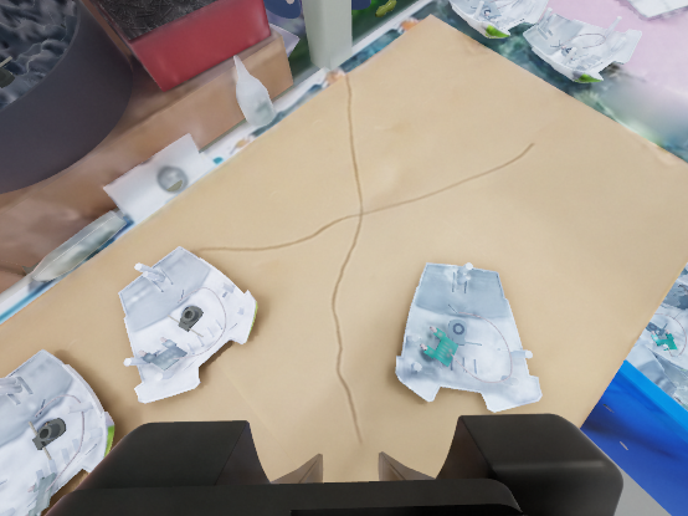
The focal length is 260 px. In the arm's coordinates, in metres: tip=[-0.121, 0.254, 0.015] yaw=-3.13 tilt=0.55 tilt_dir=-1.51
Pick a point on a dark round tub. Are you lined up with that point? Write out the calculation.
Dark round tub: pixel (62, 121)
Spot straight below the gripper: (352, 421)
Gap right in the picture ≈ -0.225 m
Gap up in the picture ≈ 0.229 m
Picture right, in the arm's axes = (cos(yaw), sin(yaw)) = (cos(-3.13), sin(-3.13)) = (-1.000, -0.012)
Picture up, in the arm's axes = (-sin(yaw), cos(yaw)) = (0.012, -1.000)
Move = gap right · picture right + gap up · picture up = -0.225 · (-1.000, -0.012) + 0.229 · (0.012, -1.000) = (0.228, -0.226) m
Goal = tip + move = (-0.121, 0.254) + (0.228, -0.226) = (0.107, 0.028) m
Length of the move = √(0.228² + (-0.226)²) = 0.321 m
Lined up (within 0.02 m)? 0.321 ≥ 0.02, so no
